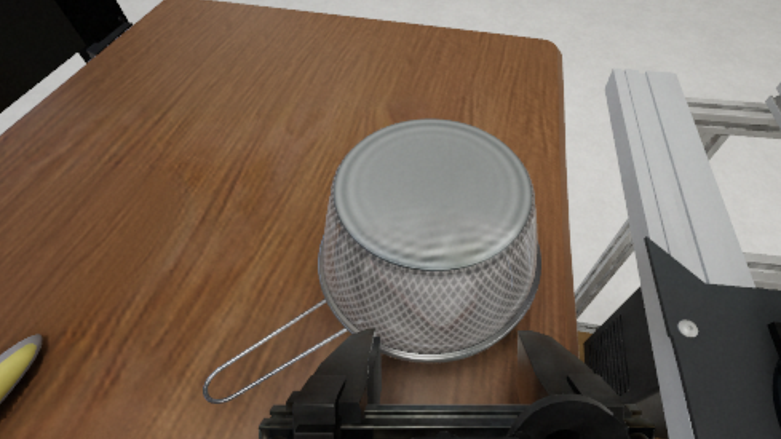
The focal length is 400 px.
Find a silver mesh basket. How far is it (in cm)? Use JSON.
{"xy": [459, 275], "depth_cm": 14.0}
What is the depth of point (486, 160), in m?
0.170
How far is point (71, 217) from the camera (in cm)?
24.8
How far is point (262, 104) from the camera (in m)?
0.318
